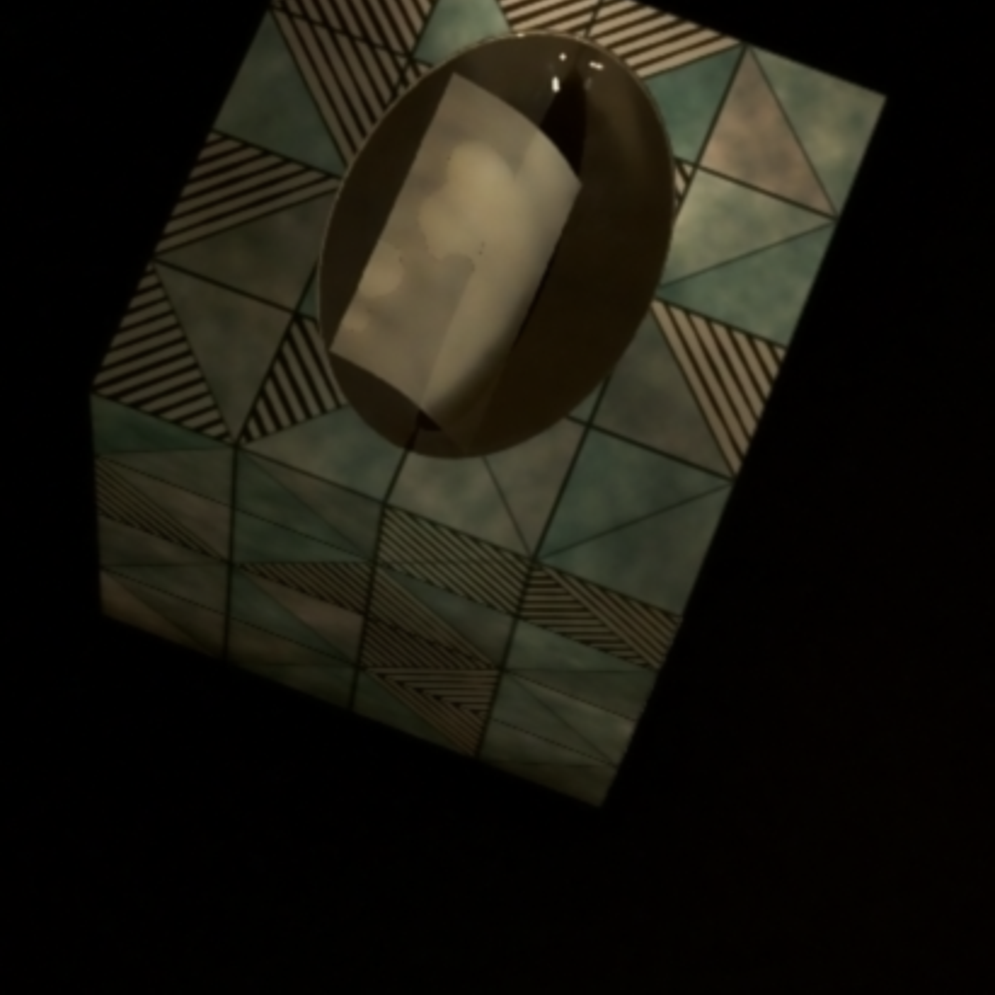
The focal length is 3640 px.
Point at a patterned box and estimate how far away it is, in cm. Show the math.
Position in the image: (550, 296)
Opposite edges: (165, 225), (747, 454)
Apparent size = √((747 − 165)² + (454 − 225)²) = 625 px
Real size ≈ 11.1 cm
Depth = focal length × real size ÷ apparent size = 3640 × 11.1 ÷ 625 = 64.6 cm
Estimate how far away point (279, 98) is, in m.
0.653
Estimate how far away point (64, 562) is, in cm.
75.3
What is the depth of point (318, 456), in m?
0.631
